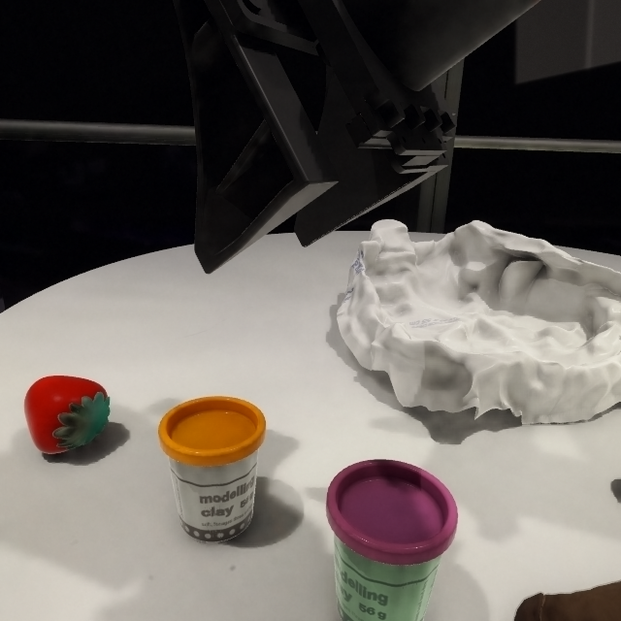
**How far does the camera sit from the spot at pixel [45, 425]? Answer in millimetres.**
286 millimeters.

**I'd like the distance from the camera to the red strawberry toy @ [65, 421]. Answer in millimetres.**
285 millimeters.

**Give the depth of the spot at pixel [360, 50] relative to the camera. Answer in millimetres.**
163 millimeters.

